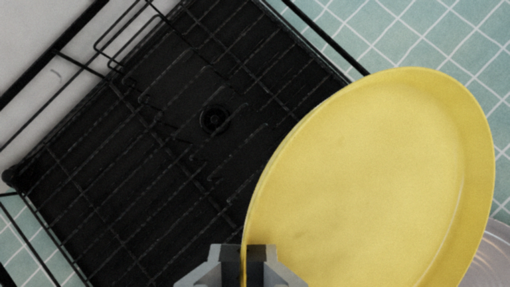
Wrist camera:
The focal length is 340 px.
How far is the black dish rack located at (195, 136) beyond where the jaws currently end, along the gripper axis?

292 mm

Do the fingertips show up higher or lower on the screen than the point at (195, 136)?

Lower

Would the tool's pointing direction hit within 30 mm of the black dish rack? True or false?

False

